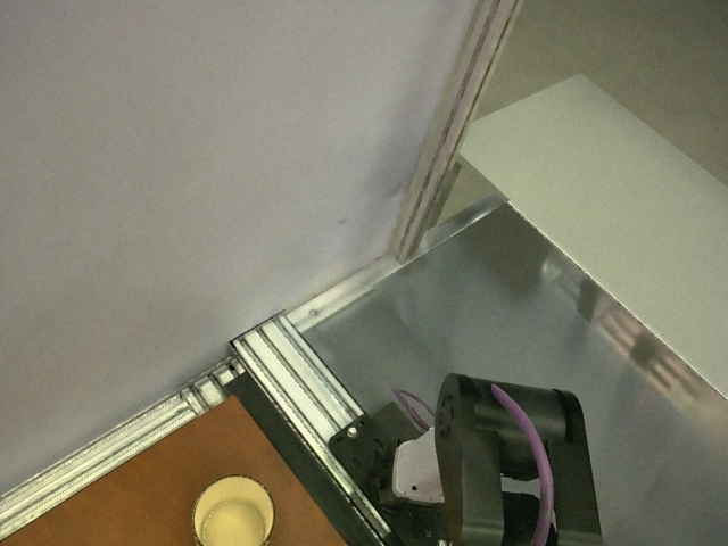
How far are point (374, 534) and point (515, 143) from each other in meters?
0.878

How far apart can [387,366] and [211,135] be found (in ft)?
1.551

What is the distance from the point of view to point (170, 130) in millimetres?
495

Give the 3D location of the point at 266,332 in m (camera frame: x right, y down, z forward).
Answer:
(-0.143, 0.088, 0.887)

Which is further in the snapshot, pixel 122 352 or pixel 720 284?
pixel 720 284

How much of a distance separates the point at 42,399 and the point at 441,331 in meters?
0.555

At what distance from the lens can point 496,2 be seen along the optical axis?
645 millimetres

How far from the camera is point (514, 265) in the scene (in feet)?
3.445

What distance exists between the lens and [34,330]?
1.842ft

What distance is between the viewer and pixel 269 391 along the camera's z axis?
83.6 cm

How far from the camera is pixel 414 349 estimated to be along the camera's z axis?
36.00 inches

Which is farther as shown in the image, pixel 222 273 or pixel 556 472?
pixel 222 273

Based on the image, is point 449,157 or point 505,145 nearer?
point 449,157

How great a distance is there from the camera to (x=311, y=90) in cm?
58.0

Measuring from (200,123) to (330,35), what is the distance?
142 millimetres

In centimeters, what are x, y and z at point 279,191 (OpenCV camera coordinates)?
(-9.4, -9.1, 67.1)

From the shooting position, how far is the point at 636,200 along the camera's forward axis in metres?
1.280
